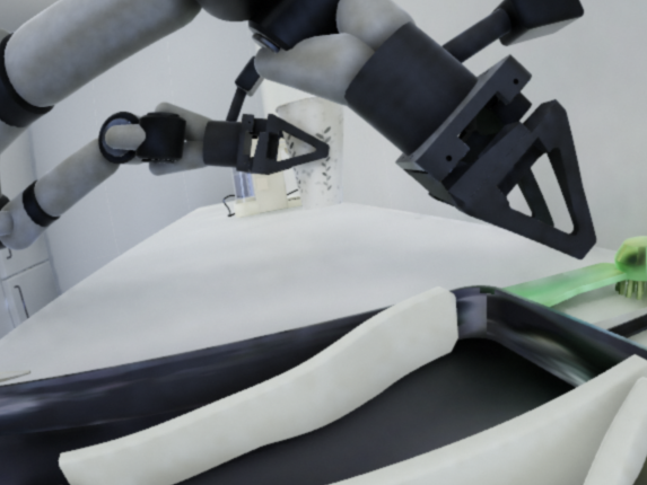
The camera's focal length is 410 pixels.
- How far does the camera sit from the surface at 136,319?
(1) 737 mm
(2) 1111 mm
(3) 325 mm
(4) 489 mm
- (3)
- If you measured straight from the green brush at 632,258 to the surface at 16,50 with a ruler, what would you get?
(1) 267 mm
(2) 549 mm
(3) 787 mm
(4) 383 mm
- (4)
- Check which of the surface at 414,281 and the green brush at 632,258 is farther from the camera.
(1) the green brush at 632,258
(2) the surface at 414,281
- (2)
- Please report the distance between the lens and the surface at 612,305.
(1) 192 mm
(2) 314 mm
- (1)
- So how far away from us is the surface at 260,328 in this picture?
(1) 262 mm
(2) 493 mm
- (1)
